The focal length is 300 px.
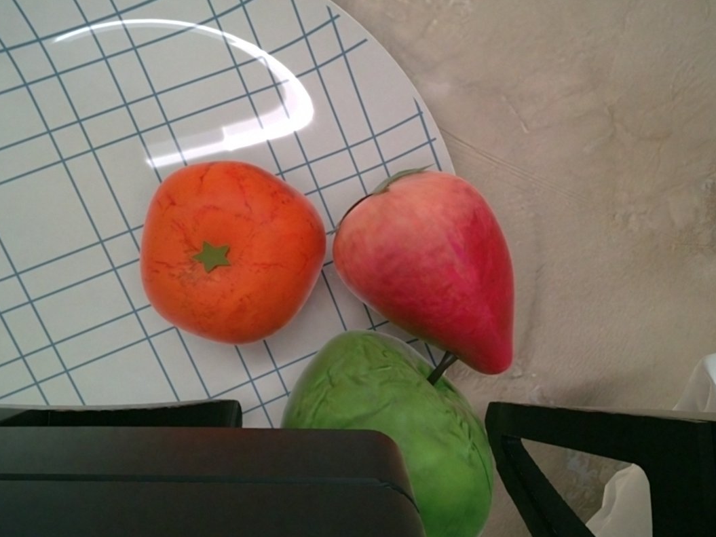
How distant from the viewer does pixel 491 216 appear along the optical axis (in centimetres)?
8.7

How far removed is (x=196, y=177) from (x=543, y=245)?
15.7 cm

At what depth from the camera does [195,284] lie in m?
0.079

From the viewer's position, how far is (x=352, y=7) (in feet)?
0.447

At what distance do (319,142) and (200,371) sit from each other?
0.114 metres

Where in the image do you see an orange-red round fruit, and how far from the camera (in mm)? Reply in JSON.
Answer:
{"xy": [220, 231], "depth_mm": 80}

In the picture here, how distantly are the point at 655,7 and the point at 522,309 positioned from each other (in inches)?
6.59

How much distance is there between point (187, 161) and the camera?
125 mm

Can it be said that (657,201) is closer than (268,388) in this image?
No

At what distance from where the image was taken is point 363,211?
0.276 ft

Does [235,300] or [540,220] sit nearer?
[235,300]

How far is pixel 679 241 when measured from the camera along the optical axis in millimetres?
163

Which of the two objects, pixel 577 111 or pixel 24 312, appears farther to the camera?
pixel 577 111

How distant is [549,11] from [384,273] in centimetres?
16.7

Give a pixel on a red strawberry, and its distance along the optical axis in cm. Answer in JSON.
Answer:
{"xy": [464, 286], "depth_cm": 8.0}

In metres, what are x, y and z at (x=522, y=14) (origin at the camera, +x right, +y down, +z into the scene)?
(0.079, -0.123, 0.147)

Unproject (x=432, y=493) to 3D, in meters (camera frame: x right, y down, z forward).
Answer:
(0.017, 0.053, 0.070)

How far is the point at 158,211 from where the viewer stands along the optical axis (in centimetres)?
7.9

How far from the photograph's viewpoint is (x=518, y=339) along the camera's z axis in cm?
15.5
